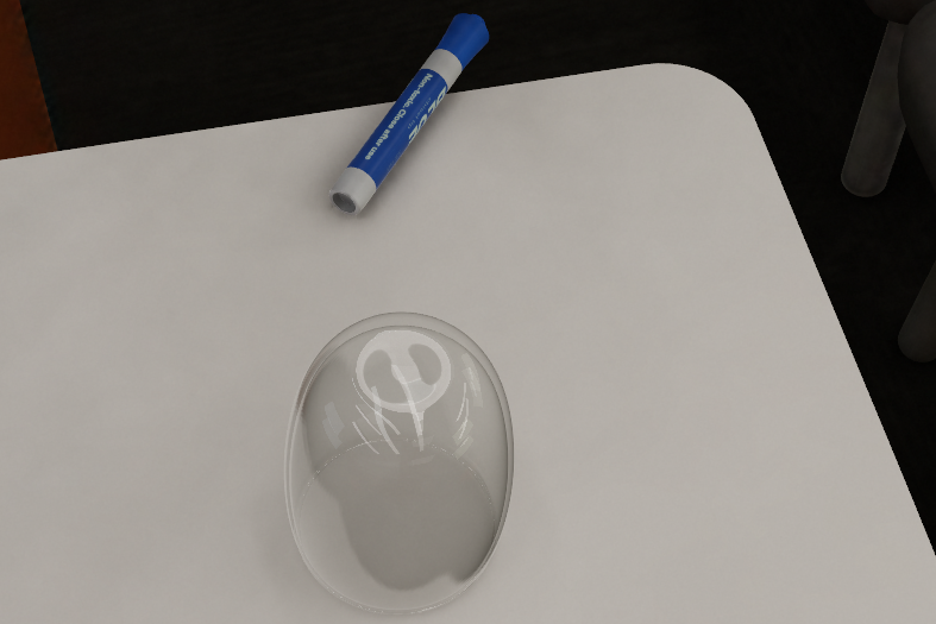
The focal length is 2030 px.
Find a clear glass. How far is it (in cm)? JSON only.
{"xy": [389, 537], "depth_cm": 73.4}
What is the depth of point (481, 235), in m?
0.88
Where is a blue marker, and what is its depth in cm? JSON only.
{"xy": [377, 150], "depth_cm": 88.5}
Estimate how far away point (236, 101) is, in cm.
171.8
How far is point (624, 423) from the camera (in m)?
0.84
